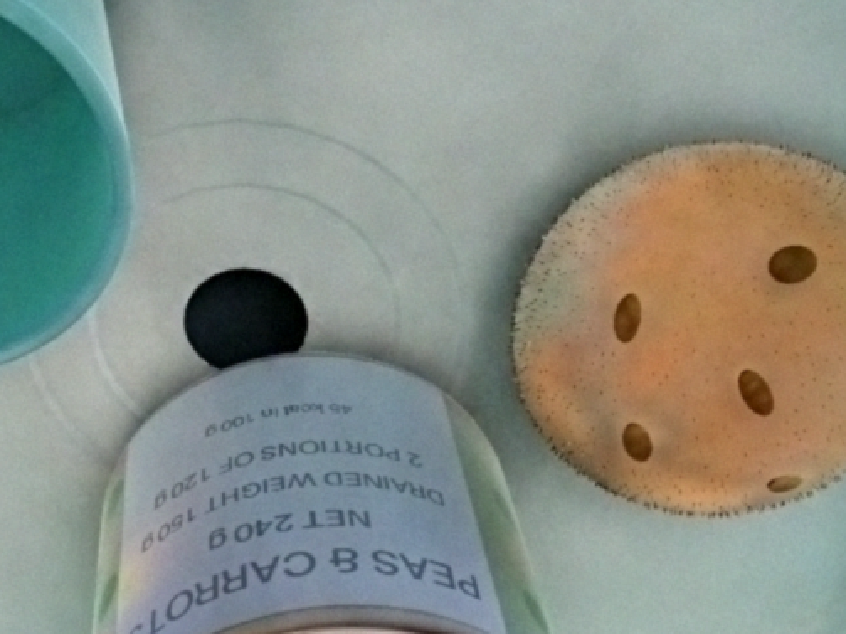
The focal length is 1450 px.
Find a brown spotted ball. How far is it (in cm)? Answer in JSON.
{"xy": [708, 293], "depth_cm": 17.6}
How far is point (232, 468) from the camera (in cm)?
18.8
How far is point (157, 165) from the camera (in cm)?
19.6
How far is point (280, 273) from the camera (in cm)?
20.8
